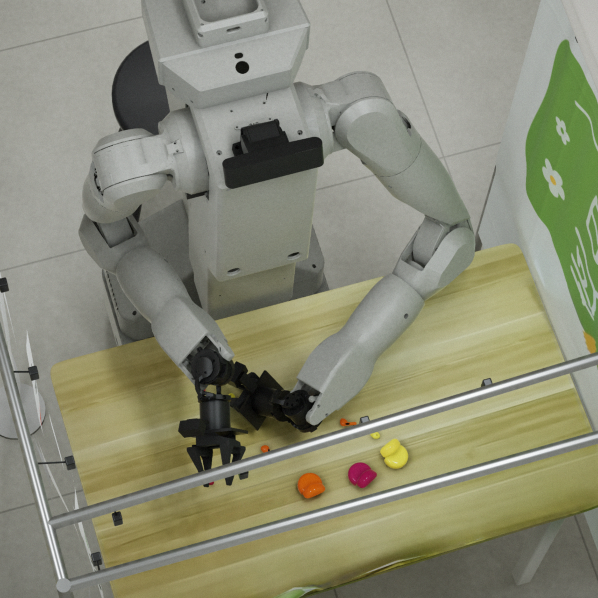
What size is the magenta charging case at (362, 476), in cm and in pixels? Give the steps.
Actual size ≈ 5.3 cm
Edge pixels: (351, 465), (369, 483)
Size in pixels = √((369 − 351)² + (483 − 465)²) = 25 px
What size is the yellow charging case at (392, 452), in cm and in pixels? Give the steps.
Actual size ≈ 5.5 cm
Edge pixels: (385, 444), (403, 465)
Size in pixels = √((403 − 385)² + (465 − 444)²) = 28 px
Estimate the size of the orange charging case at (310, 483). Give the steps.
Actual size ≈ 5.0 cm
Edge pixels: (298, 490), (320, 479)
Size in pixels = √((320 − 298)² + (490 − 479)²) = 25 px
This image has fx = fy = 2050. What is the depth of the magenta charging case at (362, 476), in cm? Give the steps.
Distance from the camera = focal length × actual size ÷ size in pixels = 2050 × 5.3 ÷ 25 = 434.6 cm
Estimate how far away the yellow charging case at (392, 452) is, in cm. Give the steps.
Distance from the camera = focal length × actual size ÷ size in pixels = 2050 × 5.5 ÷ 28 = 402.7 cm
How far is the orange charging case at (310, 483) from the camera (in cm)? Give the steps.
Distance from the camera = focal length × actual size ÷ size in pixels = 2050 × 5.0 ÷ 25 = 410.0 cm
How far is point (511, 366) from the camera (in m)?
4.188
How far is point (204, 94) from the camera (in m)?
3.543
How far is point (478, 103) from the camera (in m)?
5.259
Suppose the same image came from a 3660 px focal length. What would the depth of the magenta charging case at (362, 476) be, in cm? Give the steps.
Distance from the camera = focal length × actual size ÷ size in pixels = 3660 × 5.3 ÷ 25 = 775.9 cm
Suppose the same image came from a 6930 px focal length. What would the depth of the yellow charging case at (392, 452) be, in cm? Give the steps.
Distance from the camera = focal length × actual size ÷ size in pixels = 6930 × 5.5 ÷ 28 = 1361.2 cm
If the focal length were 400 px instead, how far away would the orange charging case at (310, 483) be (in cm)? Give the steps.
Distance from the camera = focal length × actual size ÷ size in pixels = 400 × 5.0 ÷ 25 = 80.0 cm
